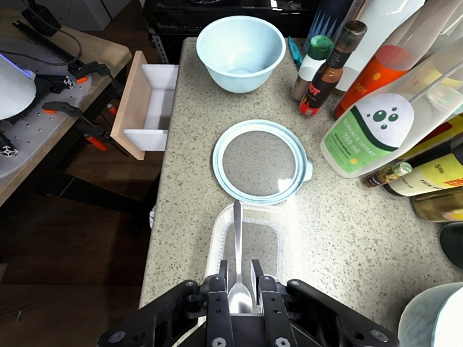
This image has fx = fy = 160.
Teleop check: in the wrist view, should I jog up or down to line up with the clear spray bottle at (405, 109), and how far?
Up by 179mm.

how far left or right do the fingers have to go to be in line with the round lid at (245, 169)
Right by 19mm.

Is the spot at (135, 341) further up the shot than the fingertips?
No.

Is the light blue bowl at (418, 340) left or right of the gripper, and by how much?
Right by 205mm.

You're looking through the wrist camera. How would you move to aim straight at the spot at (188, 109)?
Left by 112mm and up by 276mm.

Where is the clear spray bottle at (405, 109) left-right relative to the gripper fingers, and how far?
Right by 203mm.

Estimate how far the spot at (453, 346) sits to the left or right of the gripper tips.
Right by 299mm.

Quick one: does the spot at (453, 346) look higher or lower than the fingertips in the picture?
Lower.

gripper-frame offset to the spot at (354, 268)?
Right by 200mm, down by 50mm and forward by 114mm.

